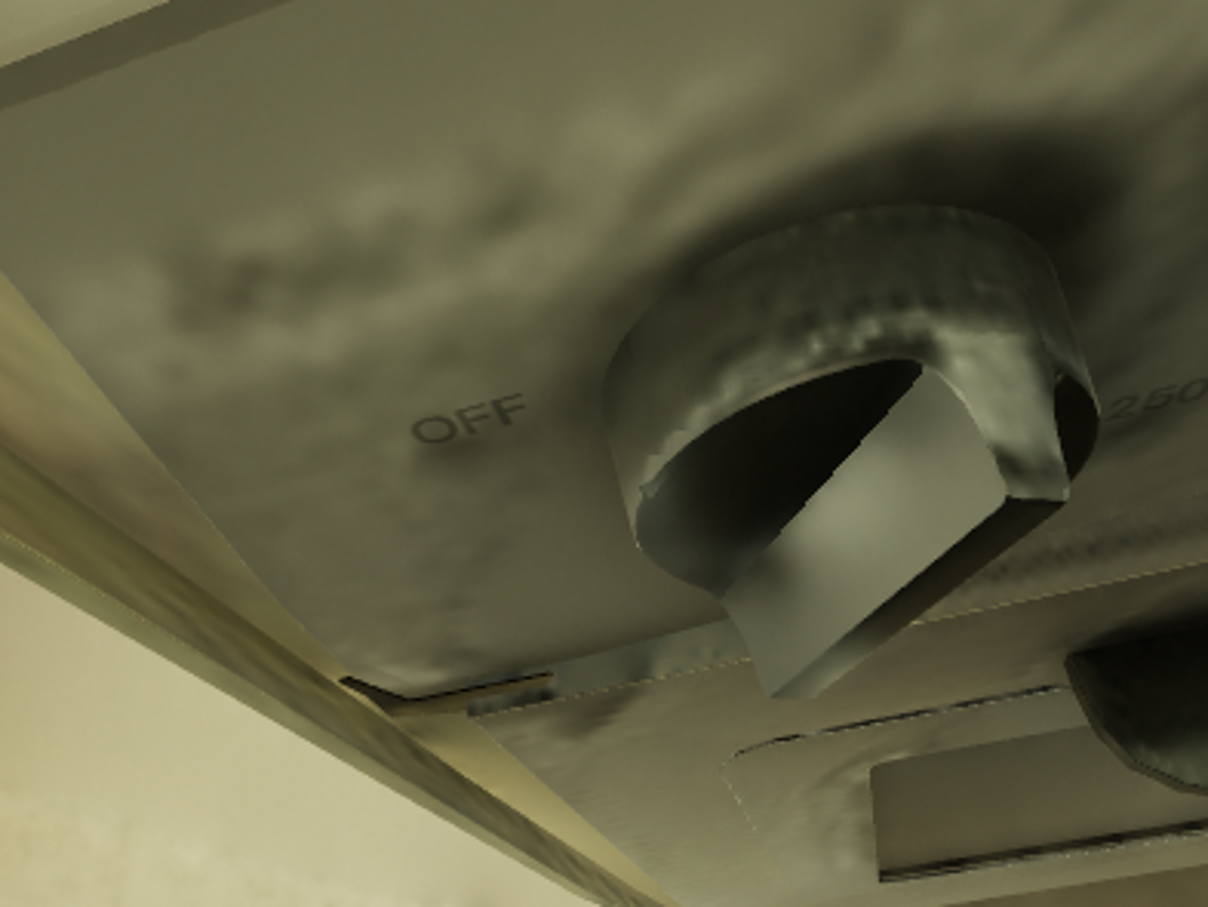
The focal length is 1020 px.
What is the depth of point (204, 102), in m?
0.062
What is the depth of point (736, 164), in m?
0.071
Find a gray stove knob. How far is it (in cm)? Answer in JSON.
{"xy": [889, 361], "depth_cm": 7.0}
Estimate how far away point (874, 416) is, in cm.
7.5
